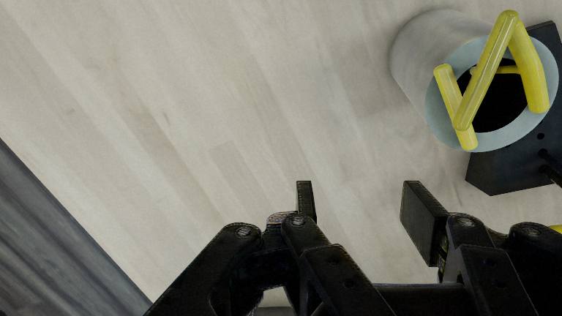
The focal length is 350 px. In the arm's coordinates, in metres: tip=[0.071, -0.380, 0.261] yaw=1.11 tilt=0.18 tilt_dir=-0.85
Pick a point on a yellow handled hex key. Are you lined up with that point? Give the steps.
Yellow handled hex key: pixel (526, 66)
Spot straight below the gripper: (328, 54)
Offset right in the picture ≈ 0.135 m
Offset up in the picture ≈ 0.031 m, after correcting for the viewing angle (in raw pixels, the point is below the landing spot)
Picture right, in the arm's axes = (cos(yaw), sin(yaw)) = (cos(1.11), sin(1.11)) = (0.445, 0.896)
Picture up, in the arm's axes = (-sin(yaw), cos(yaw)) = (-0.896, 0.445)
Move = offset right * picture right + offset up * picture up = 0.135 * (0.445, 0.896) + 0.031 * (-0.896, 0.445) = (0.032, 0.135) m
Target = tip + move = (0.071, -0.380) + (0.032, 0.135) = (0.103, -0.245) m
Length of the move = sqrt(0.032^2 + 0.135^2) = 0.139 m
Lined up (within 0.02 m)? 0.139 >= 0.02, so no
